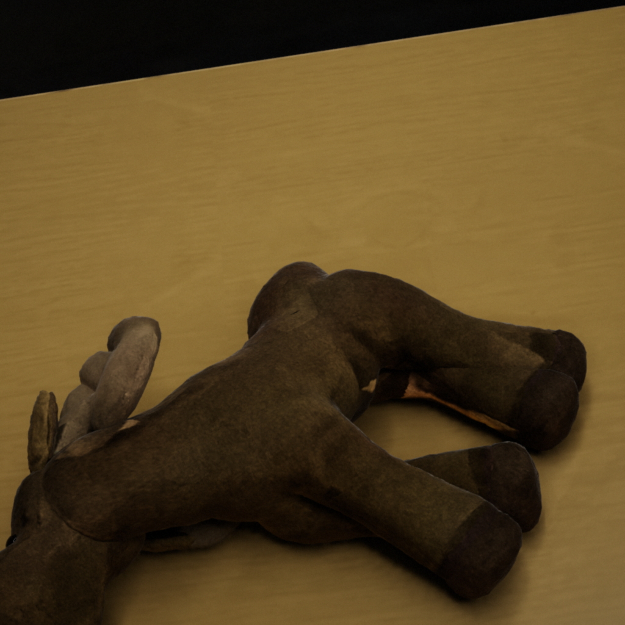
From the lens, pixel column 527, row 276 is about 71.1 cm away.
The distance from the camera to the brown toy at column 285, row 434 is 58.9 cm.
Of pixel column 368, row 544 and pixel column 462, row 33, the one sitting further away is pixel column 462, row 33.
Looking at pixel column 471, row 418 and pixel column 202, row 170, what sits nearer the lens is pixel column 471, row 418.
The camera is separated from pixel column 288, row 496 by 60.3 cm.
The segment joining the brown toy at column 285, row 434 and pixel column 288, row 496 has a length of 2.6 cm.
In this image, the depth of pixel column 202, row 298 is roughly 72.5 cm.
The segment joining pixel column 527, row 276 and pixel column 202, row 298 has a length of 13.1 cm.
